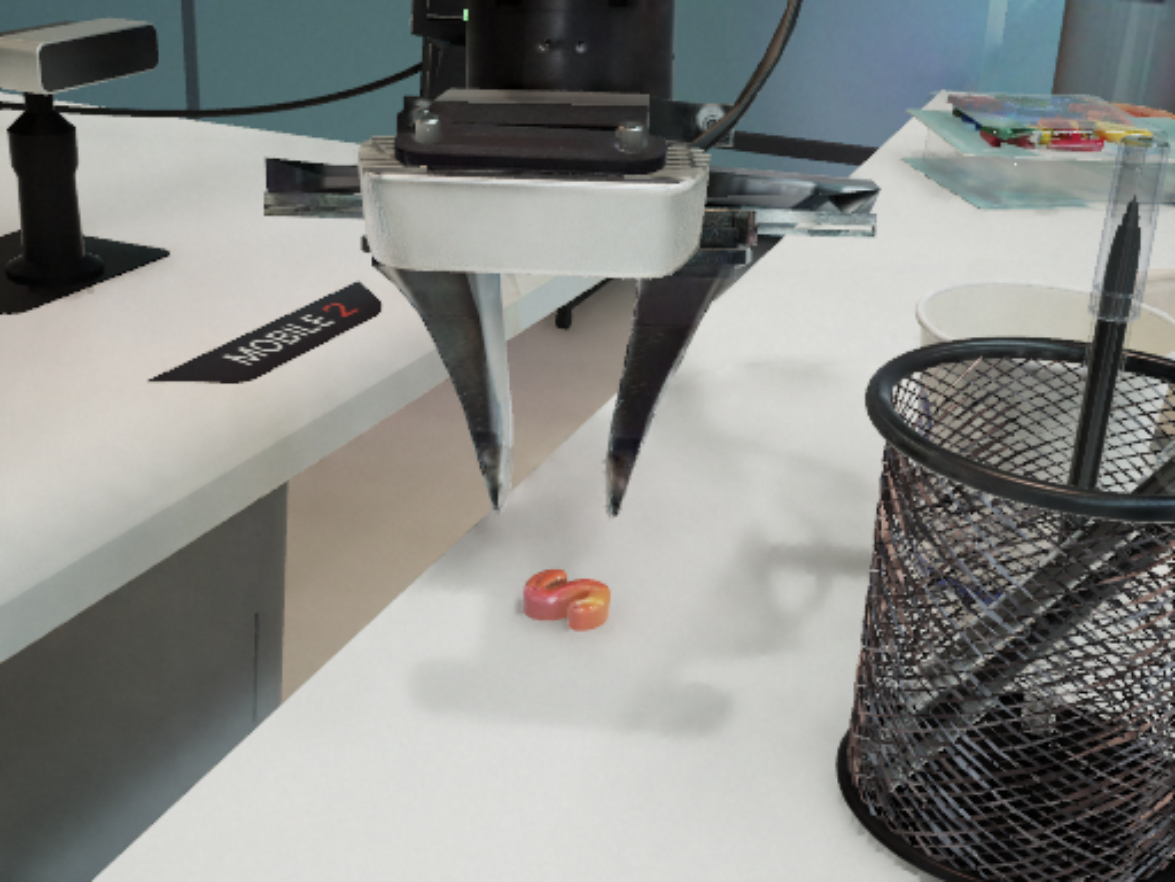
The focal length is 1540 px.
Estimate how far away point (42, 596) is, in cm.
47.2
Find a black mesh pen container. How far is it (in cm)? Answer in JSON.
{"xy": [983, 816], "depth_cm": 31.8}
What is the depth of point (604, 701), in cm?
38.9
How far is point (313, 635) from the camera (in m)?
1.859
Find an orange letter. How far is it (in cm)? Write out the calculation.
Position in the image: (554, 586)
Endpoints: (523, 587), (610, 612)
Size in the image = √((610 − 523)² + (612 − 587)²) = 91 px
Actual size ≈ 2.5 cm
Distance from the camera = focal length × actual size / size in the image = 1540 × 2.5 / 91 = 42.3 cm
